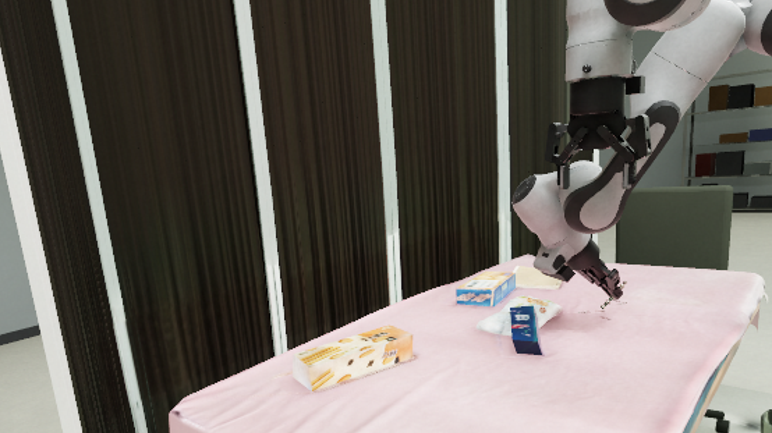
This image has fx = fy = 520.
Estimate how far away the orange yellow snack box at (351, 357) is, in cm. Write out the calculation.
True span ≈ 24.4 cm
Opposite edges: (292, 375), (412, 339)
Span in pixels = sqrt((412 - 292)^2 + (375 - 339)^2) = 125 px
Depth = focal length * true span / span in pixels = 520 * 24.4 / 125 = 101.5 cm
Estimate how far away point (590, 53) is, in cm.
73.5
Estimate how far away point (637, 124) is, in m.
0.744
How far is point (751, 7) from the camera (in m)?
0.839
